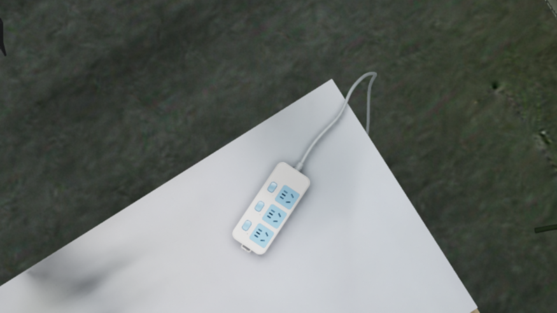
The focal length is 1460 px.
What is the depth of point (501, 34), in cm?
345.2
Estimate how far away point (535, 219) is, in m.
3.415
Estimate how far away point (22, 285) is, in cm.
264.7
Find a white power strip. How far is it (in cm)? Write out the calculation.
Pixel: (282, 189)
Edges: (256, 195), (288, 216)
Span in pixels = √((288 − 256)² + (216 − 195)²) = 38 px
Actual span ≈ 7.0 cm
Distance = focal length × actual span / span in pixels = 1460 × 7.0 / 38 = 268.9 cm
